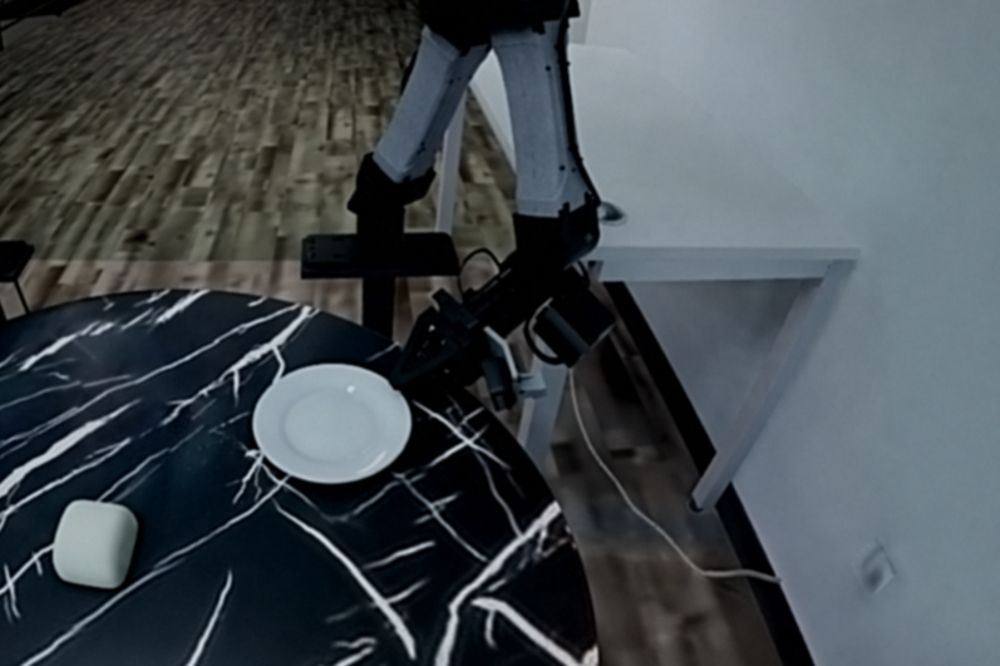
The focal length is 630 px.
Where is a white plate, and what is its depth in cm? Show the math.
Location: (360, 433)
Endpoints: (252, 423), (411, 423)
Size in the image = 411 - 252 = 159 px
True size ~ 15.4 cm
Depth = focal length * true size / size in the image = 630 * 15.4 / 159 = 61.0 cm
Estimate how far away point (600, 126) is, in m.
1.234
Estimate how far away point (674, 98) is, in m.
1.459
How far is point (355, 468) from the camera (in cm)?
54.5
